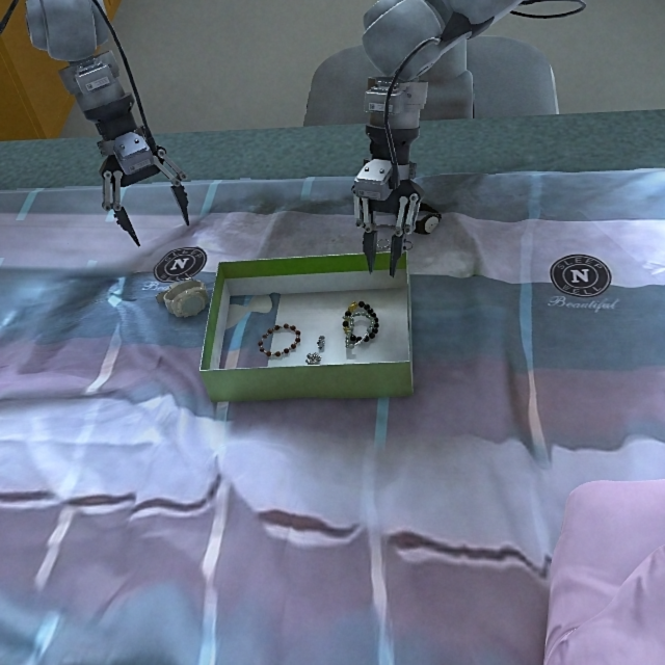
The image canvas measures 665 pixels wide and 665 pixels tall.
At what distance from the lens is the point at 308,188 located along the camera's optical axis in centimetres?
144.3

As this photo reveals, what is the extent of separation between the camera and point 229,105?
248.3 cm

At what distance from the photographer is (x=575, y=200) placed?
4.427 ft

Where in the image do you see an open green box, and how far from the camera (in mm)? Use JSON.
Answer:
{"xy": [319, 289], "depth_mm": 1282}

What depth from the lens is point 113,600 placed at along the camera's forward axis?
997mm

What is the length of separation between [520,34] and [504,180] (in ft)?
4.379

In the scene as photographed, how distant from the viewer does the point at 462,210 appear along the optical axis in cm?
134.7

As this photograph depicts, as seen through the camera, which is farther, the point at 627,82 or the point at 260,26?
the point at 260,26

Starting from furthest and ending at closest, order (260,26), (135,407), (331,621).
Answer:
(260,26) > (135,407) > (331,621)

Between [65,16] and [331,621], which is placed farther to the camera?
[65,16]

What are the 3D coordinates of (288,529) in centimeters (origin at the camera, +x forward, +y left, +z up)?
(102.9, 5.2, -23.2)

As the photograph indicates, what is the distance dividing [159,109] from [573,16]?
124.1 cm

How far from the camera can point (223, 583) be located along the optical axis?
99.8 cm

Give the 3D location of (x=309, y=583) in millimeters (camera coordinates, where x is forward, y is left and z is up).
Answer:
(993, 27, -285)

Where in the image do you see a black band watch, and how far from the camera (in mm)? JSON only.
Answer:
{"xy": [425, 224], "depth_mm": 1326}

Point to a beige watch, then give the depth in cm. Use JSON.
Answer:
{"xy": [178, 303], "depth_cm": 126.2}

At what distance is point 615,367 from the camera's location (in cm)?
113.3

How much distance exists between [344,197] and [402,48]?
1.338ft

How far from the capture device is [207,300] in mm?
1287

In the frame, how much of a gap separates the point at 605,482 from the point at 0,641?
693 mm
